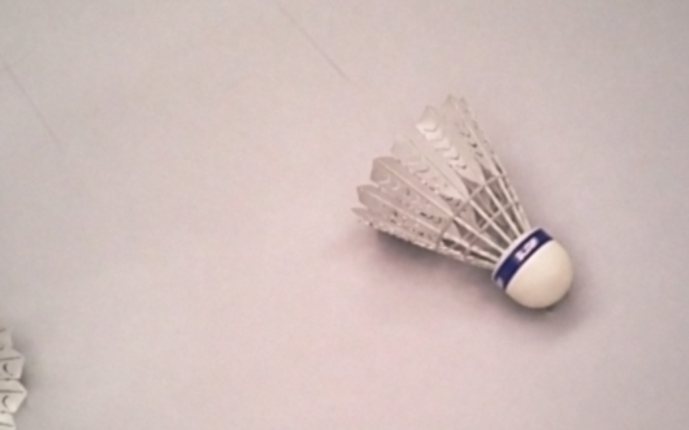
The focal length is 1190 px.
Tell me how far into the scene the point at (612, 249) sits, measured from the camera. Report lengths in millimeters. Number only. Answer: 448
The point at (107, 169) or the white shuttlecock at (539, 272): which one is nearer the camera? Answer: white shuttlecock at (539, 272)
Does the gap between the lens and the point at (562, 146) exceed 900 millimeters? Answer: No
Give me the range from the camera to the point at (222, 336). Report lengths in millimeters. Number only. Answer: 459
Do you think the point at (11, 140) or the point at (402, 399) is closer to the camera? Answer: point at (402, 399)
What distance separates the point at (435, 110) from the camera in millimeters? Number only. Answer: 429
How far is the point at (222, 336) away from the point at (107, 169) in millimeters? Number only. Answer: 107
